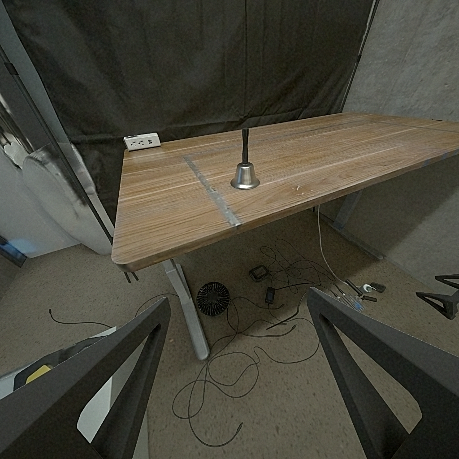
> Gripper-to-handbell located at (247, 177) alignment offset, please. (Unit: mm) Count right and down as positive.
34, -49
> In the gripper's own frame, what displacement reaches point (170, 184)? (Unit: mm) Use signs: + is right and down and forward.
-175, -28, 387
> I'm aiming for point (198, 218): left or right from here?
left
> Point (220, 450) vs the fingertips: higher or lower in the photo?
lower
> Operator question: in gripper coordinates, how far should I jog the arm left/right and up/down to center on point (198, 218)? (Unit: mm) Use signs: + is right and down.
-70, 22
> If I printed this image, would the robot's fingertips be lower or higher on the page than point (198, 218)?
lower
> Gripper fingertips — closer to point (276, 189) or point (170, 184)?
point (276, 189)
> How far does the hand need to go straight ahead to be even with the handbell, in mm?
338
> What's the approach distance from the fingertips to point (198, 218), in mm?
232
